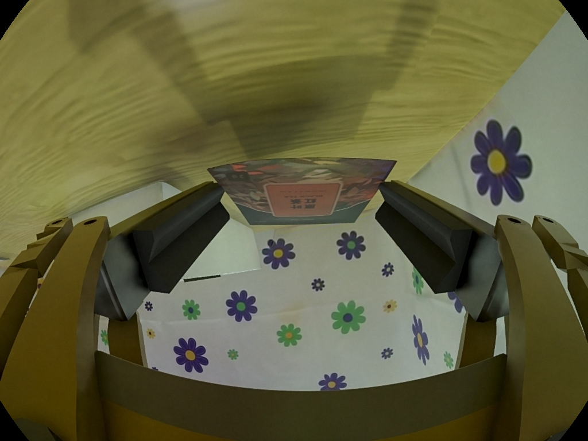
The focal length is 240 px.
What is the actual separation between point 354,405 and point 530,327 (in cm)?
1.8

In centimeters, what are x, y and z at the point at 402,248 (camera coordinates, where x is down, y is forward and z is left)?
(1.1, 8.4, -4.1)

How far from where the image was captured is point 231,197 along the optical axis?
0.410 ft

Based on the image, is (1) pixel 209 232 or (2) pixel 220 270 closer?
(1) pixel 209 232

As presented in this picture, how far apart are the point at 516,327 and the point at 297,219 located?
0.491 feet

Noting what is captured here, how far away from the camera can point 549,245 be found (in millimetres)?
31

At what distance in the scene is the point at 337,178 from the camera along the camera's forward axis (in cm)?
10.5

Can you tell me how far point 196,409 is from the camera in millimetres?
14

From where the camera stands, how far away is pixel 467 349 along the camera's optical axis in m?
0.039

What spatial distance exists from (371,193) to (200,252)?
0.297 ft

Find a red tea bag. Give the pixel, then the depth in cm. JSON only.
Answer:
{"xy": [275, 182], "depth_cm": 10.8}

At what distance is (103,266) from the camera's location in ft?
0.141

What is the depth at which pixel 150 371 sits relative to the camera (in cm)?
1.6

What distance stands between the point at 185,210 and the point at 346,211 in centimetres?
10.3

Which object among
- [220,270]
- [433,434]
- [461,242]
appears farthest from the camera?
[220,270]

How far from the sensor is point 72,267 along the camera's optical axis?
2.4 centimetres

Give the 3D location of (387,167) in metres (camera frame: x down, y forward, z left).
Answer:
(-0.023, 0.097, -0.041)

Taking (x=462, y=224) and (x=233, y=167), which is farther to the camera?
(x=233, y=167)
